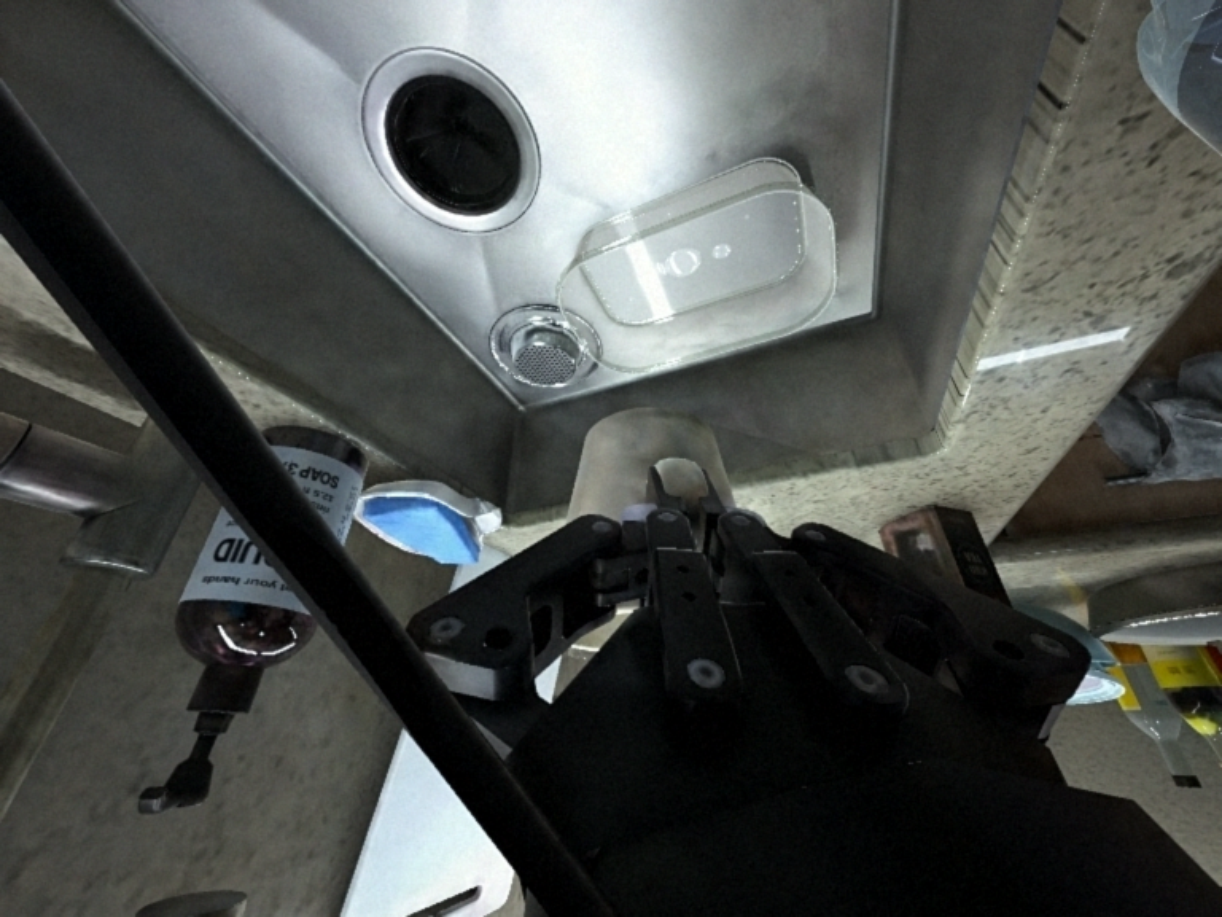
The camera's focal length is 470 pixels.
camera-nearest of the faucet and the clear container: The faucet
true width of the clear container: 132 mm
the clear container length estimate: 207 mm
